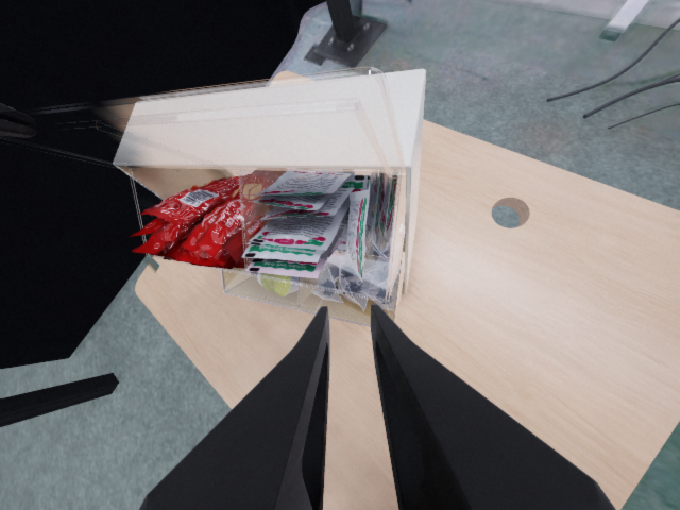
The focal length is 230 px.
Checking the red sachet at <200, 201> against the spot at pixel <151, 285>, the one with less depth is the red sachet at <200, 201>.
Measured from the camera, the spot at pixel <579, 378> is 282 millimeters away.
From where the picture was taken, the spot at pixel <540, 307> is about 307 millimeters away.
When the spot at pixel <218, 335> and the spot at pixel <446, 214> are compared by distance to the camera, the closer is the spot at pixel <446, 214>.
